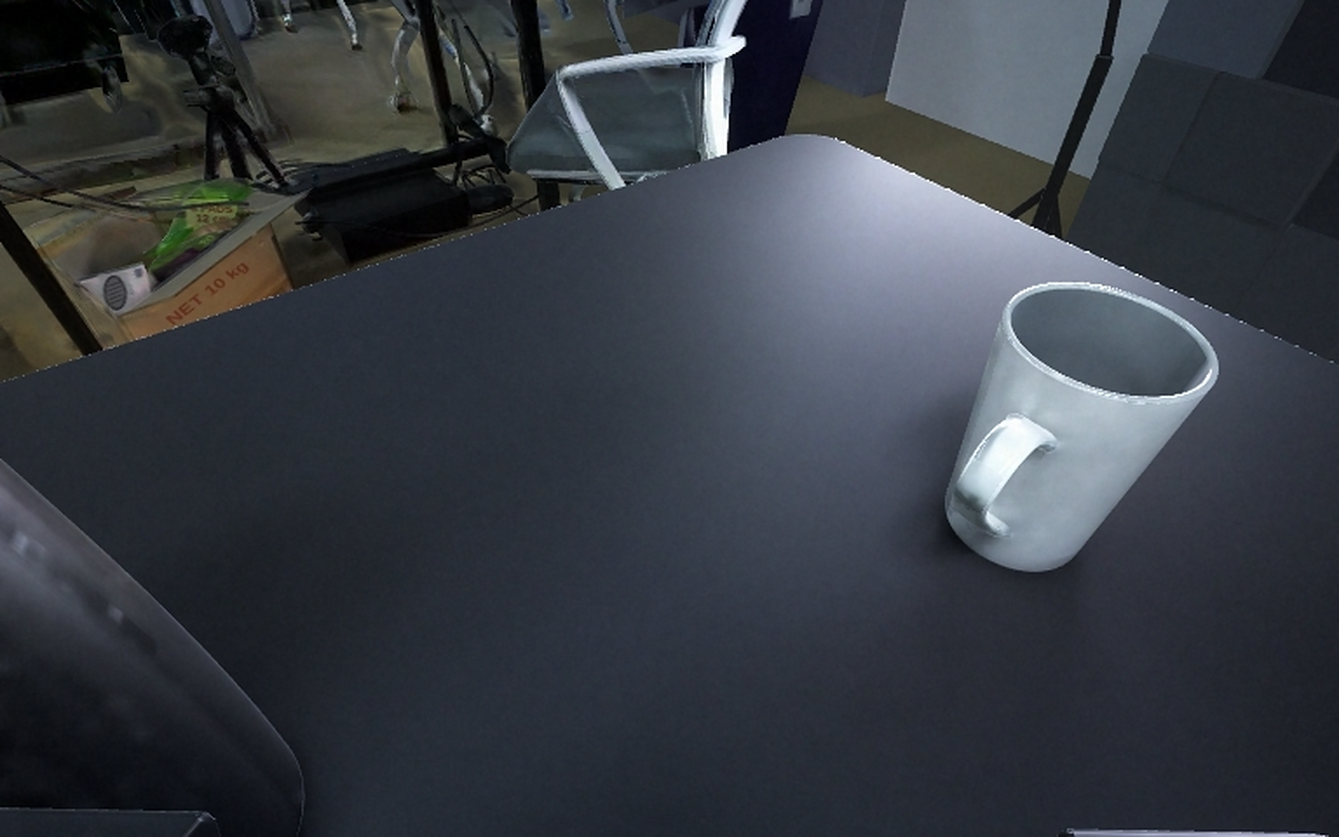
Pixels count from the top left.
Prompt: Before I pick it up, is the white mug wider than 200 mm?
Response: No.

Prompt: Next: overall length of the white mug. (Unit: mm) Leave out the unit.
Response: 141

Prompt: what is distance of the white mug to the camera
(Unit: mm) Leave out the unit.
Response: 298

